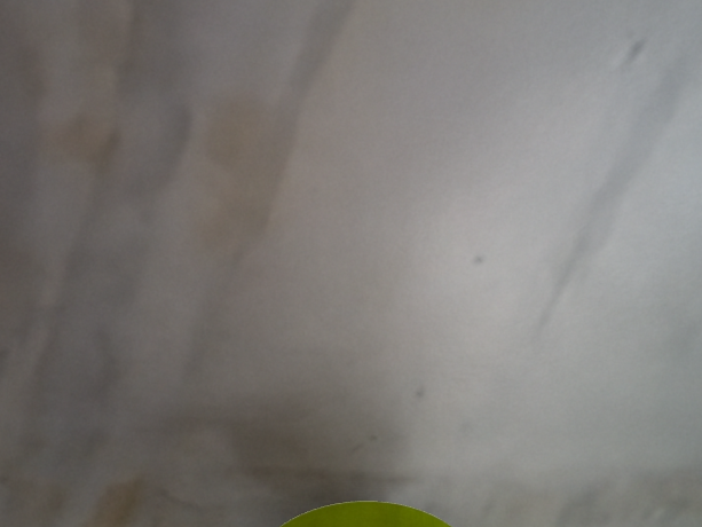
Question: Identify the one closer to the camera: the spot at pixel (x=73, y=474) or the spot at pixel (x=585, y=46).
Answer: the spot at pixel (x=585, y=46)

Question: Range to the spot at pixel (x=400, y=7)?
Answer: 3.7 inches

Question: the camera and the spot at pixel (x=208, y=312) more than 3 inches apart?
Answer: yes

Question: I want to know how far the spot at pixel (x=589, y=388) is from the camera.
Answer: 4.6 inches

Question: 7.6 inches — is the spot at pixel (x=589, y=472) closer than that to the camera?
Answer: yes

